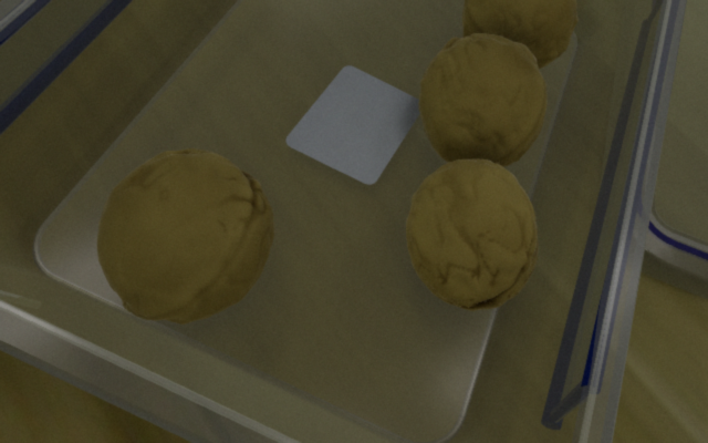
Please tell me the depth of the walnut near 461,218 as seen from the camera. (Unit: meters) About 0.138 m from the camera.
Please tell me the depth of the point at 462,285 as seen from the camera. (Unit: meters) About 0.140 m from the camera.
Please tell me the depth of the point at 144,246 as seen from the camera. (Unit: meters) About 0.117 m from the camera.
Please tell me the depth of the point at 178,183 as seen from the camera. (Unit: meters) About 0.120 m from the camera.
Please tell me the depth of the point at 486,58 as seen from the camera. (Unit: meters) About 0.159 m from the camera.
